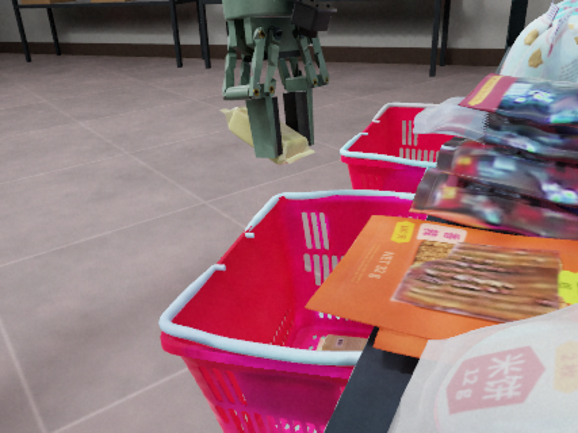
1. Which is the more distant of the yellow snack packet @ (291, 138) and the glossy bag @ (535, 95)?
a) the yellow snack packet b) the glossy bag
a
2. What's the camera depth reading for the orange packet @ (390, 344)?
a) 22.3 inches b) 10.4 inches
b
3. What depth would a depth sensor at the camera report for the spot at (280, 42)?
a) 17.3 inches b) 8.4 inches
a
